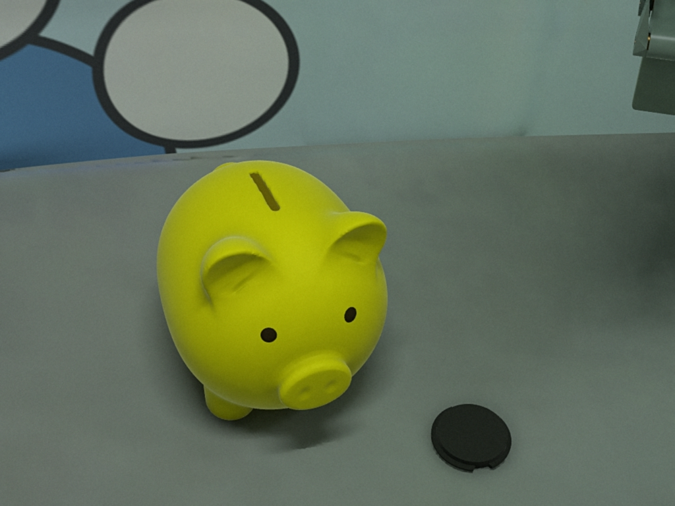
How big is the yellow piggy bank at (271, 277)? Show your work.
True span ≈ 10.1 cm
Opposite edges: (270, 161), (273, 408)
Span in pixels = √((273 − 270)² + (408 − 161)²) = 247 px
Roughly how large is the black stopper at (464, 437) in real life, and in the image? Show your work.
True span ≈ 3.5 cm
Opposite edges: (431, 437), (511, 437)
Span in pixels = 511 − 431 = 80 px
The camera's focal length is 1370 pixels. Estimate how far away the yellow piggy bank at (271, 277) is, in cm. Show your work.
Depth = focal length × true span / span in pixels = 1370 × 10.1 / 247 = 56.0 cm
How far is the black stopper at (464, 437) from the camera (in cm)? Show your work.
Depth = focal length × true span / span in pixels = 1370 × 3.5 / 80 = 59.9 cm
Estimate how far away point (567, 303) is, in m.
0.65
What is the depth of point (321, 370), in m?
0.53
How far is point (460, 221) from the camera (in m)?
0.68
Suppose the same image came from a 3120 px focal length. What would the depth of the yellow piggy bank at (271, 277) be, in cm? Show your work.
Depth = focal length × true span / span in pixels = 3120 × 10.1 / 247 = 127.6 cm
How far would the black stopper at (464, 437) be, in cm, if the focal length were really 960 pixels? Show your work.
Depth = focal length × true span / span in pixels = 960 × 3.5 / 80 = 42.0 cm
